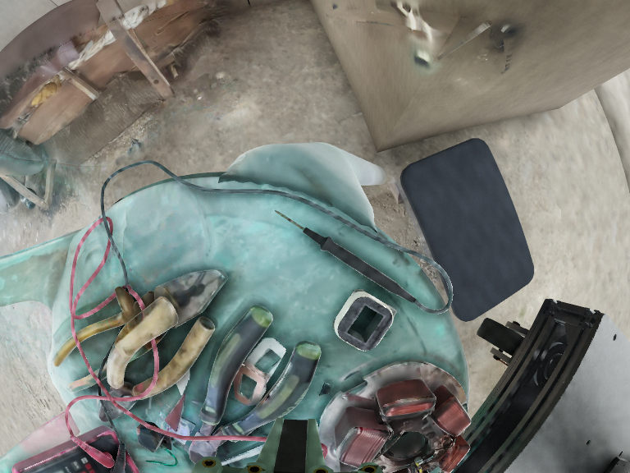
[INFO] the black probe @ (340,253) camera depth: 18.3cm
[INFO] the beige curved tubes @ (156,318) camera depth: 16.9cm
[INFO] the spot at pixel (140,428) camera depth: 18.0cm
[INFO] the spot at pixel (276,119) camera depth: 62.7cm
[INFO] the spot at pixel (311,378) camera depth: 17.6cm
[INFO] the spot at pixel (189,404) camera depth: 19.3cm
